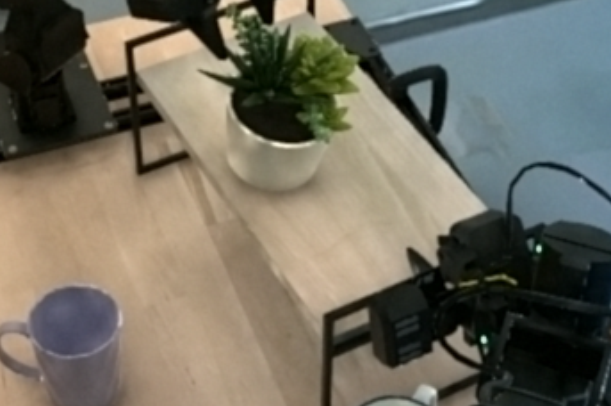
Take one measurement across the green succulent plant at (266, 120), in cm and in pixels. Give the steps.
True size ≈ 14.2 cm
Edges: (246, 181), (296, 35)
Size in pixels = √((296 - 246)² + (181 - 35)²) = 154 px
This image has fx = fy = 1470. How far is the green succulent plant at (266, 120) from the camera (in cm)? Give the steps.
Depth = focal length × true size / size in pixels = 1470 × 14.2 / 154 = 135.5 cm
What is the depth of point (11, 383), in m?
1.388
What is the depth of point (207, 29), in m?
1.262
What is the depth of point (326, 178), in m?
1.362
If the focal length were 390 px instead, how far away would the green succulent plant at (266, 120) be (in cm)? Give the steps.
Depth = focal length × true size / size in pixels = 390 × 14.2 / 154 = 36.0 cm
